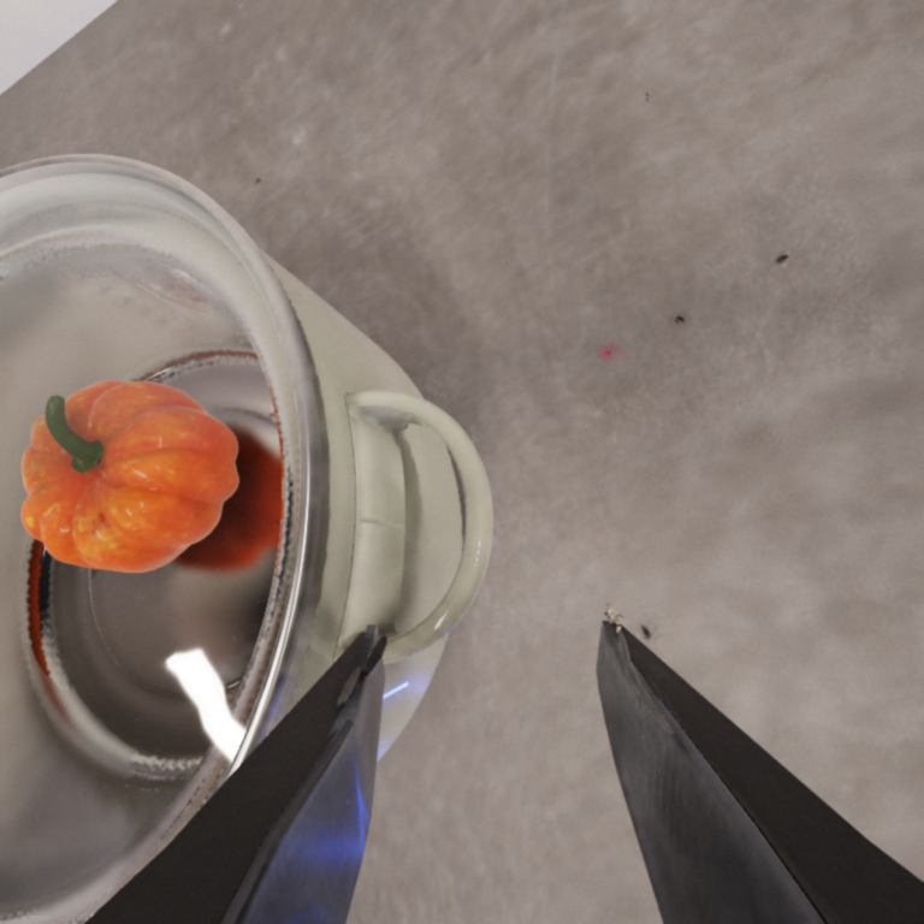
point (912, 862) forward distance from tips along the gripper's pointing direction (centimetres):
4.2
approach-axis distance from the gripper tips to point (472, 419) (centimetres):
17.6
finger-to-point (202, 201) gap (centimetres):
13.6
lateral correction for point (912, 862):
right
